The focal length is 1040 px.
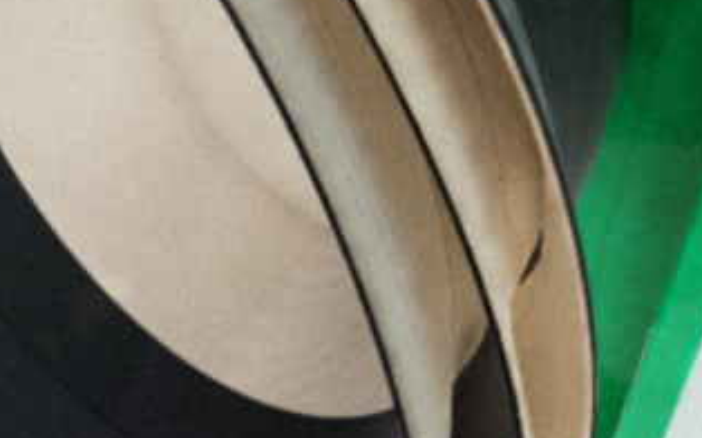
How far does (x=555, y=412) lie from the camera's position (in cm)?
17.2

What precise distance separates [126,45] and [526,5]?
0.161 m

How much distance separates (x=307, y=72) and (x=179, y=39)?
0.212 m

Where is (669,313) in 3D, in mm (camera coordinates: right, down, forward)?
(67, 20, 215)

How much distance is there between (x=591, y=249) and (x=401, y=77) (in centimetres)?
20.3

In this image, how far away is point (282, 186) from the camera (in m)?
0.311

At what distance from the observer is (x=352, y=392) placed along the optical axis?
0.251m

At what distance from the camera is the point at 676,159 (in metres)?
0.266

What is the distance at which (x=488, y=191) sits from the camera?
145 mm

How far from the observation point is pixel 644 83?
0.260 meters

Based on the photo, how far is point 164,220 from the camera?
11.98 inches

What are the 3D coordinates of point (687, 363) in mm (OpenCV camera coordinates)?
(72, 31, 218)

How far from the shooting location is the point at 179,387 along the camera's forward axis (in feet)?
0.913

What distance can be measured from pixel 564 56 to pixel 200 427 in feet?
0.453

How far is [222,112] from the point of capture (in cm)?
31.3

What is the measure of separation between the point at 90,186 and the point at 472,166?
18.9 centimetres

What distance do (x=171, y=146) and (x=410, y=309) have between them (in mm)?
205

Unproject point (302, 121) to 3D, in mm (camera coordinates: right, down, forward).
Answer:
(-4, -9, 96)
